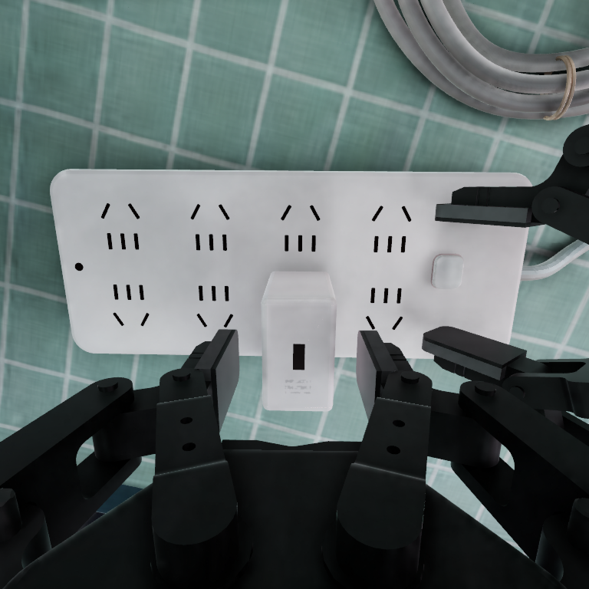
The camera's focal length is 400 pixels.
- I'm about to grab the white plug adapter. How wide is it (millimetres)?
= 28
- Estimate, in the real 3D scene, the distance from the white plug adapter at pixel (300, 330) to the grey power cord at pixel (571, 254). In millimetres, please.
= 156
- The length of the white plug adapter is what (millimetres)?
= 61
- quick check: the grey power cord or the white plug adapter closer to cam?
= white plug adapter
